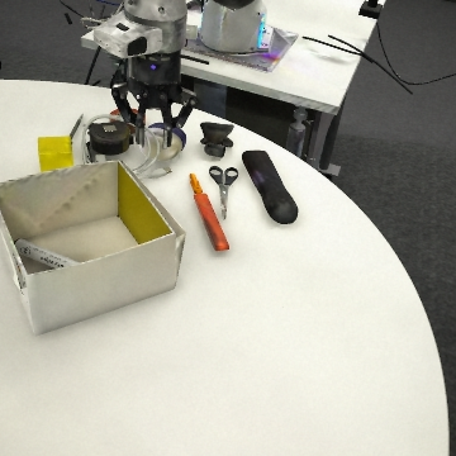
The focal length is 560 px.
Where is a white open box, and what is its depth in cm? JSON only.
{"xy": [132, 262], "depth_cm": 66.7}
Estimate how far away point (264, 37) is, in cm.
135.4
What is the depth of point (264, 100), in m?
1.389
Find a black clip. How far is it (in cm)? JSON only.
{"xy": [217, 134], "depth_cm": 100.9}
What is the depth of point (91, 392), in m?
0.611
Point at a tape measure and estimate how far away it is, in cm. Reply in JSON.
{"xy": [119, 142], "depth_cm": 95.1}
